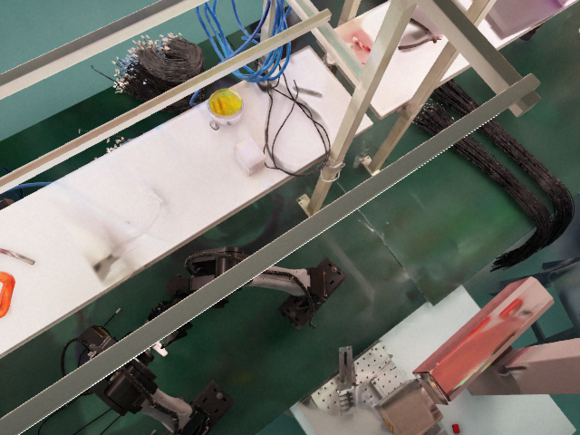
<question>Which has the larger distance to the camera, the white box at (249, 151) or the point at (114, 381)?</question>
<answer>the white box at (249, 151)</answer>
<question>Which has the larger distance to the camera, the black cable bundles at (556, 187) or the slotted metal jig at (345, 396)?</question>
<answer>the black cable bundles</answer>
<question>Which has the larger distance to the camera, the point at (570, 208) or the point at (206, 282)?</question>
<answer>the point at (570, 208)</answer>
